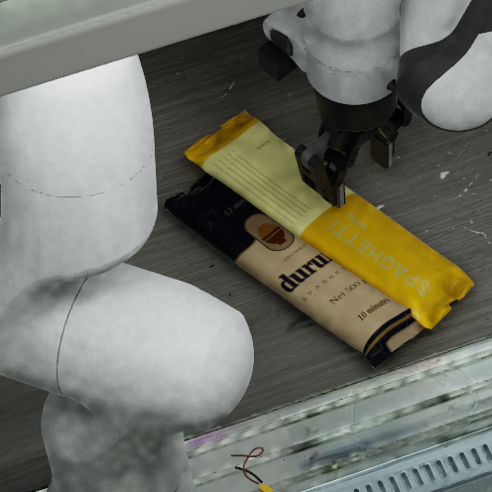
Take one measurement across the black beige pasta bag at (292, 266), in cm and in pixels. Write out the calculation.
Physical size ≈ 5.6 cm
Edges: (275, 291), (309, 245)
Size in pixels = √((309 - 275)² + (291 - 245)²) = 57 px
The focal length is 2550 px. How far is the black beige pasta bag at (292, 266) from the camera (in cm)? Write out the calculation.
Depth = focal length · physical size / size in pixels = 2550 · 5.6 / 57 = 250.5 cm
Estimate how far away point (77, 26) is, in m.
1.342
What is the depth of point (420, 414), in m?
2.286
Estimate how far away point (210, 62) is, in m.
2.560
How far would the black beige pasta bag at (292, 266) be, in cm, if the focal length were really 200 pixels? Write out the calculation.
Depth = focal length · physical size / size in pixels = 200 · 5.6 / 57 = 19.6 cm
